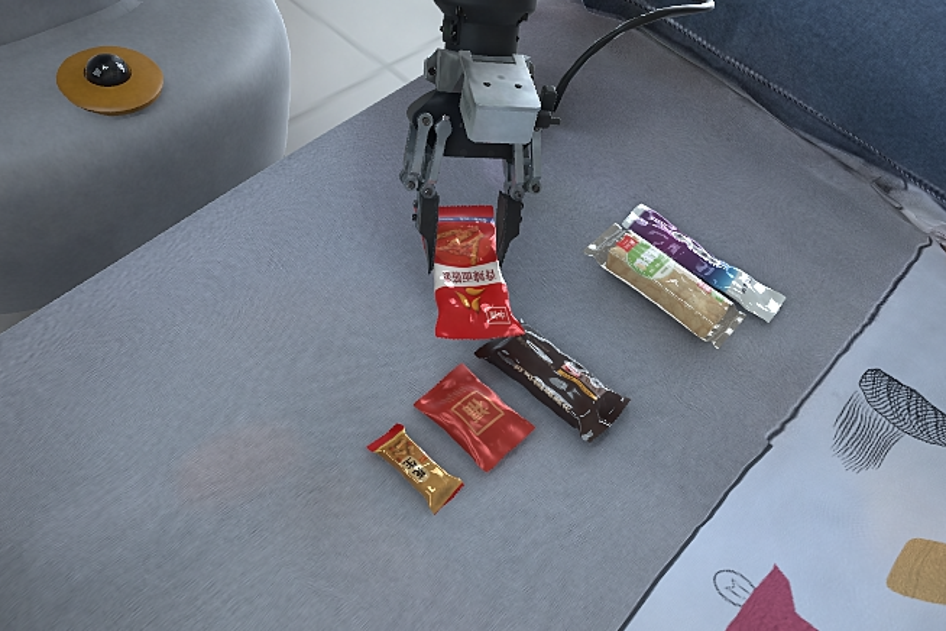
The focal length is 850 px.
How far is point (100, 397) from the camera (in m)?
0.591
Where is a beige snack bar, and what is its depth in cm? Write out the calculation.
Location: (674, 290)
Opposite edges: (599, 235), (731, 331)
Apparent size = √((731 − 599)² + (331 − 235)²) = 163 px
Actual size ≈ 14.4 cm
Depth = focal length × actual size ÷ apparent size = 850 × 14.4 ÷ 163 = 75.1 cm
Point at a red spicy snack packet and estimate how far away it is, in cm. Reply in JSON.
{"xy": [463, 295], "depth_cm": 61.7}
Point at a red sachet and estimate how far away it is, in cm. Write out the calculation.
Location: (495, 437)
Opposite edges: (439, 383), (510, 450)
Apparent size = √((510 − 439)² + (450 − 383)²) = 98 px
Actual size ≈ 7.6 cm
Depth = focal length × actual size ÷ apparent size = 850 × 7.6 ÷ 98 = 65.9 cm
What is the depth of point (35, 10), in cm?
82.4
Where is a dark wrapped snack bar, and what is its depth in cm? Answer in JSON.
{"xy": [564, 400], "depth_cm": 65.7}
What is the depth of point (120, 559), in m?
0.532
